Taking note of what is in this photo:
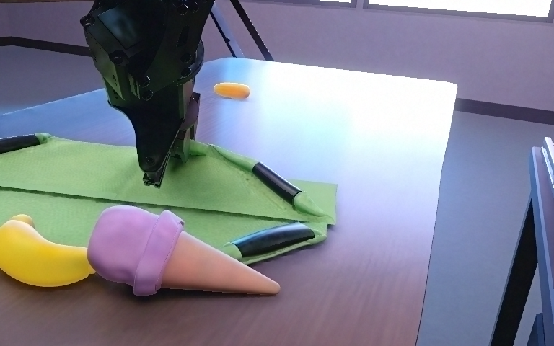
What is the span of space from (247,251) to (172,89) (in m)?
0.095

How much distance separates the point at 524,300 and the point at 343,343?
0.559m

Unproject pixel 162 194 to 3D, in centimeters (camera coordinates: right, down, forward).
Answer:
(-7.6, 1.4, 32.1)

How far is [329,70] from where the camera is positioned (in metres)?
0.861

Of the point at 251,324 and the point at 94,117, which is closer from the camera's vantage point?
the point at 251,324

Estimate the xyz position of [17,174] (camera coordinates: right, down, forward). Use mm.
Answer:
(-181, 1, 336)

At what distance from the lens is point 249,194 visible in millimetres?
324

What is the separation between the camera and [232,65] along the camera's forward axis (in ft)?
2.800

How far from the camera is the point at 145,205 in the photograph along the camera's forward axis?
31.4cm

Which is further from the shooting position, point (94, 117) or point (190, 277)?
point (94, 117)

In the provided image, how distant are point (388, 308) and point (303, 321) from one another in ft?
0.141

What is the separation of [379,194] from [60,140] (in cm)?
25.3

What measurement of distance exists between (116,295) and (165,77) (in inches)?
4.18

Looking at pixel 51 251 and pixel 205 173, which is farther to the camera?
pixel 205 173

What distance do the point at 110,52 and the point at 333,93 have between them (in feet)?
1.641

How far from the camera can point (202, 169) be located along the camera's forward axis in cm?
34.5

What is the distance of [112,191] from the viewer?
322 millimetres

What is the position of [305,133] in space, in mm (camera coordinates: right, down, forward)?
(29, -40, 490)

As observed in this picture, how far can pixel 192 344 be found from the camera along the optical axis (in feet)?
0.657

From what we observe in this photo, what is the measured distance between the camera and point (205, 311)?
22.1 cm

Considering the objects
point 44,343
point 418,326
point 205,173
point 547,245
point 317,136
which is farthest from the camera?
point 317,136

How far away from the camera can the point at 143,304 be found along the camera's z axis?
0.731ft

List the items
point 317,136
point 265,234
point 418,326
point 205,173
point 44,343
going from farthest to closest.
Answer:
1. point 317,136
2. point 205,173
3. point 265,234
4. point 418,326
5. point 44,343
